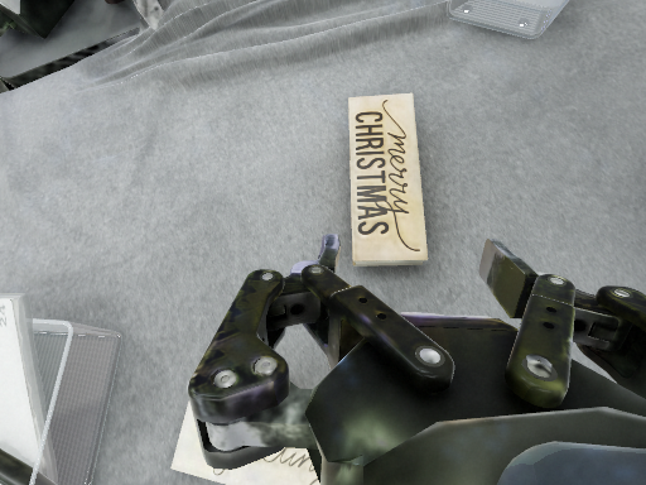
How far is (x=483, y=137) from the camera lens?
258 millimetres

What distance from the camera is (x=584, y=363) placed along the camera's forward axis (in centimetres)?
20.6

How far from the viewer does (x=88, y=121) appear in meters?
0.305

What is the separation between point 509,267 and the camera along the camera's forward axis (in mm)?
136

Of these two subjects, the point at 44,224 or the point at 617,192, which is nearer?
the point at 617,192

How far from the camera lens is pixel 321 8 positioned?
302 mm

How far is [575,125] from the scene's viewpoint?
9.91 inches

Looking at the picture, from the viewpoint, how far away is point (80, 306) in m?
0.249

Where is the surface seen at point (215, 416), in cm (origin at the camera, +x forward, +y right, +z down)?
(7.1, -2.5, 4.0)

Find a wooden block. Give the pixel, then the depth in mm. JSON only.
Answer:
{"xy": [391, 158], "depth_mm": 231}

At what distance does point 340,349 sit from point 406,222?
0.135 meters

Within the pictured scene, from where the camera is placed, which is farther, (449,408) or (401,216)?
(401,216)

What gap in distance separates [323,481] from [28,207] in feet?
1.157

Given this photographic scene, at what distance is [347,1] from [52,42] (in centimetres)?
32.1

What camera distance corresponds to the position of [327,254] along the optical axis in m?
0.139

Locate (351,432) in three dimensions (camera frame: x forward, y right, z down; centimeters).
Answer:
(6.4, 0.6, 3.9)

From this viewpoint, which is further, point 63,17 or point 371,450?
point 63,17

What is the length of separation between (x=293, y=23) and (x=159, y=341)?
12.41 inches
